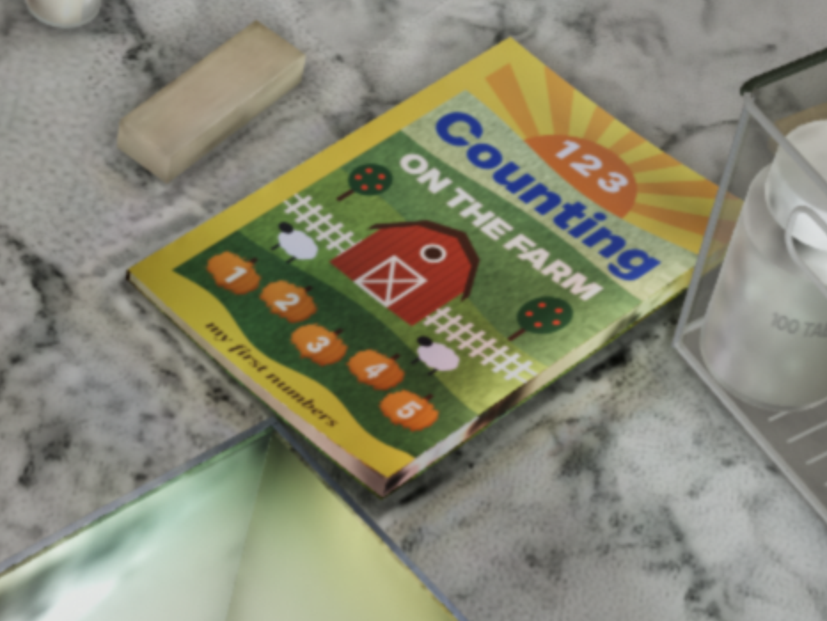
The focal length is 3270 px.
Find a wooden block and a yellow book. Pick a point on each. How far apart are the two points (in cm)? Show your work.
Wooden block: at (165, 149), depth ~ 115.8 cm
Yellow book: at (417, 272), depth ~ 114.5 cm
Offset in the image plane ~ 9.9 cm
Depth offset = 115.8 - 114.5 = 1.3 cm
Straight-line distance = sqrt(offset in the image plane**2 + depth offset**2) = sqrt(9.9**2 + 1.3**2) = 10.0 cm
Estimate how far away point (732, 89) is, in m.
1.242
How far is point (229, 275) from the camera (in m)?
1.136
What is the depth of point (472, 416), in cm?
109.3
